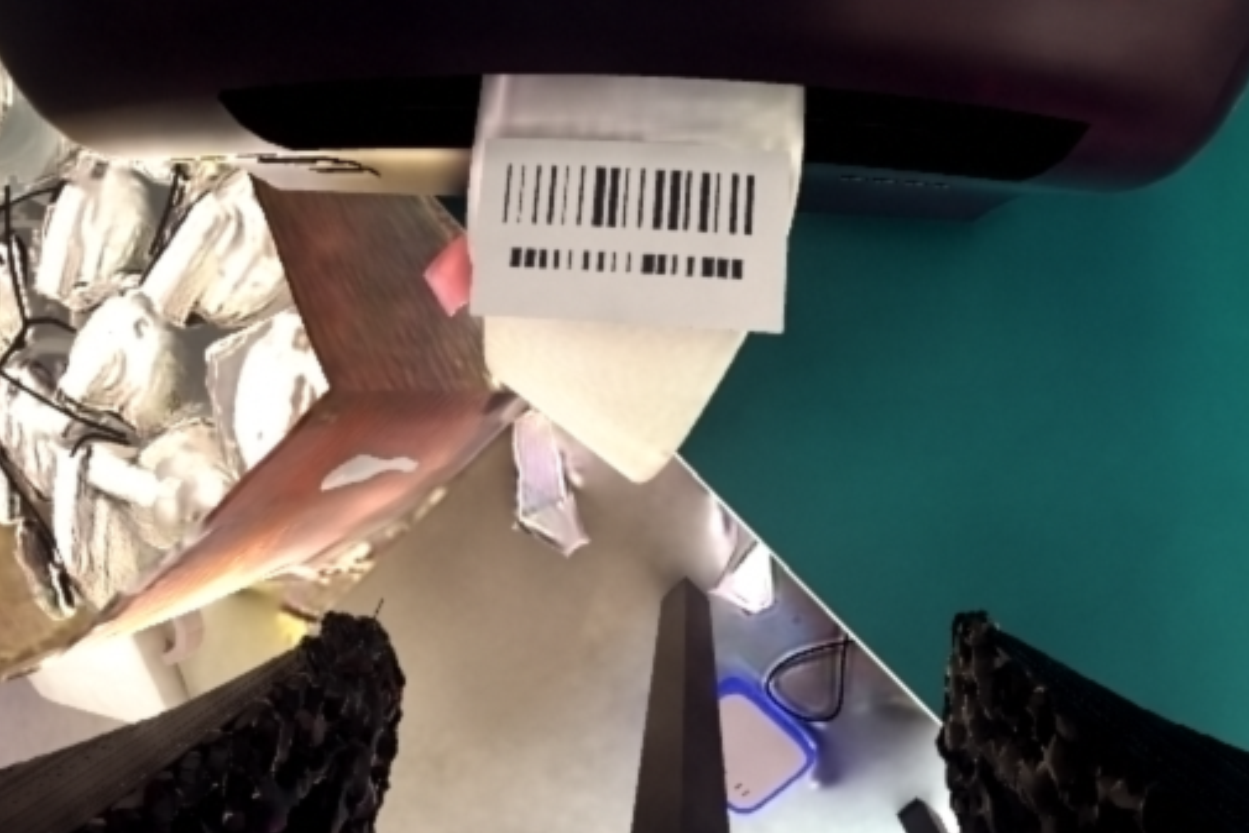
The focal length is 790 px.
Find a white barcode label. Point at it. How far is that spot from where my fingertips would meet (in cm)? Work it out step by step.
Where the fingertips would meet: at (665, 668), depth ≈ 9.2 cm
White barcode label: at (545, 243), depth ≈ 13.9 cm
Ahead = object depth − fingertip depth = 13.9 − 9.2 = 4.7 cm
Right of the fingertips ≈ -2.2 cm
Down from the fingertips ≈ -5.9 cm
Straight-line distance = √(ahead² + right² + down²) = √(4.7² + (-2.2)² + (-5.9)²) = 7.9 cm
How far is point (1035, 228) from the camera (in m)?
0.231
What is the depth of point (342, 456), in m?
0.544
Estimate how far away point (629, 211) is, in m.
0.138
